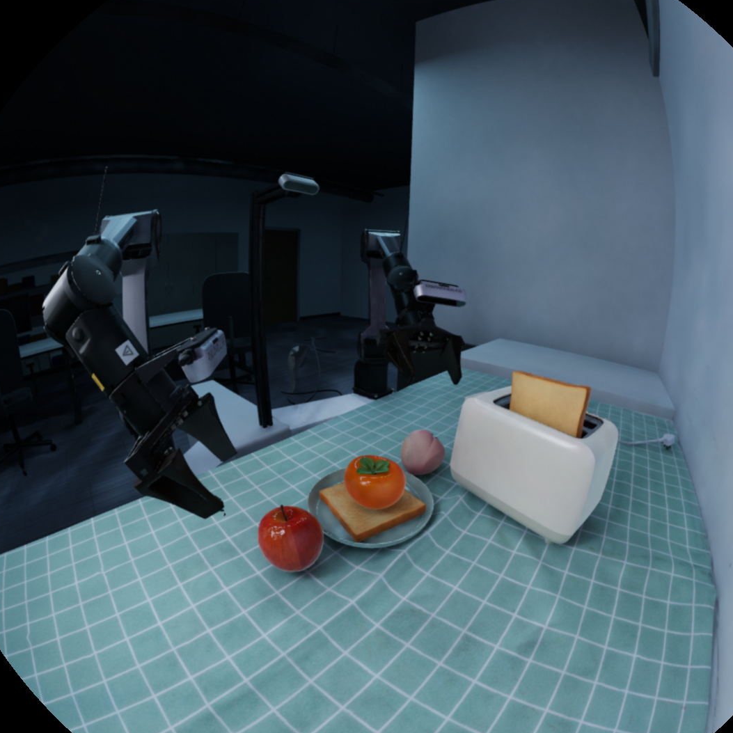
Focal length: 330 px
Prompt: From the viewpoint of this shot, is the pink peach at <423, 461> under 30 in away?
Response: Yep.

Prompt: Between the red apple at <281, 536> and the orange persimmon at <372, 477>, how much farther out is the latter? A rough figure will do. Use a full sentence.
Response: The offset in depth of the orange persimmon at <372, 477> relative to the red apple at <281, 536> is 4 in.

Prompt: depth of the spot at <577, 271>
A rough figure will do. Use a full sentence.
Response: Along the camera's viewing axis, the spot at <577, 271> is 51 in out.

Prompt: From the camera, how far is the spot at <434, 673>? A rough figure will do. Use a full sentence.
Response: The estimated depth of the spot at <434, 673> from the camera is 8 in.

